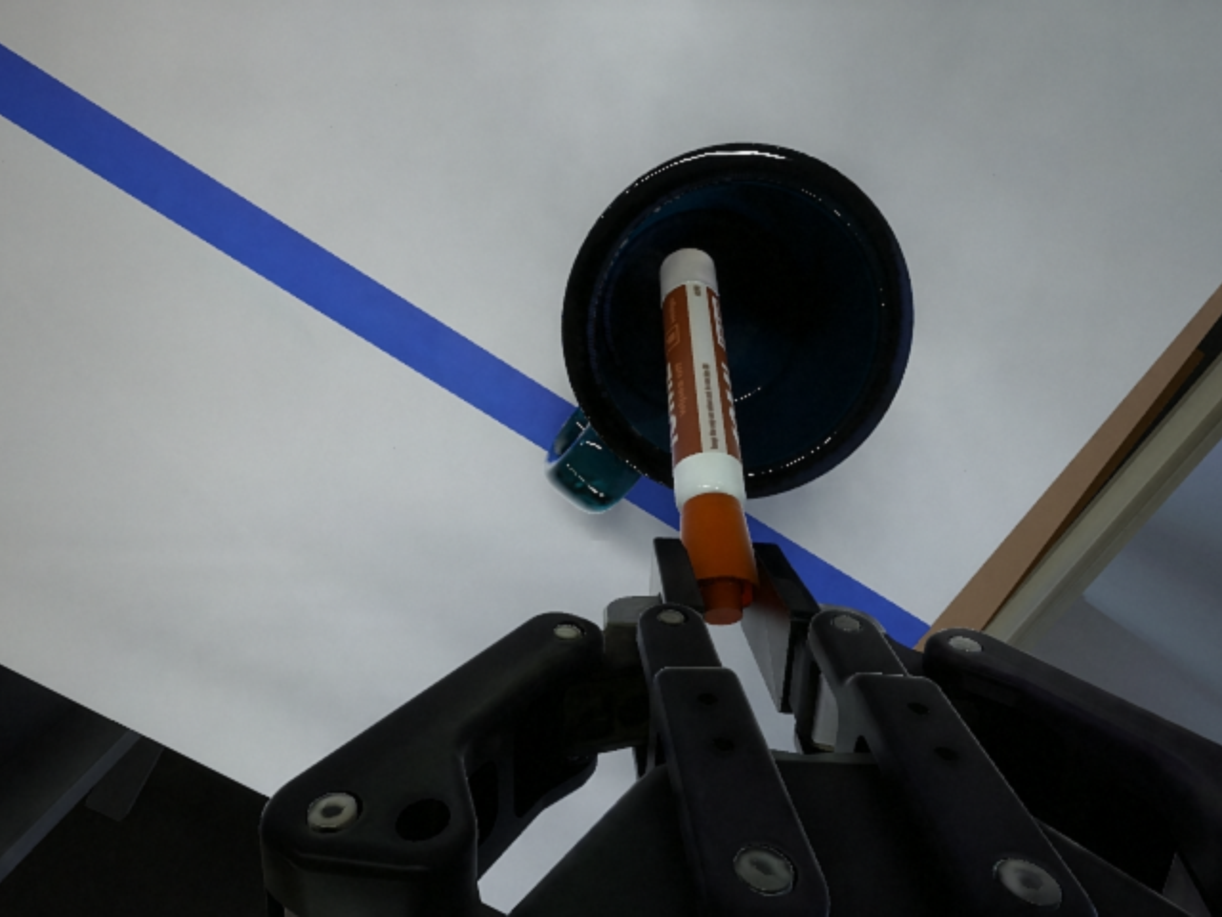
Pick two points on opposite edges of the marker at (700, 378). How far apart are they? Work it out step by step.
Real size ≈ 1.7 cm
Opposite edges: (666, 383), (729, 375)
Size in pixels = √((729 - 666)² + (383 - 375)²) = 64 px
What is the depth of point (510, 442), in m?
0.311
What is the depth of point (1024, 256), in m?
0.289
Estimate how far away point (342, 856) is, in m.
0.072
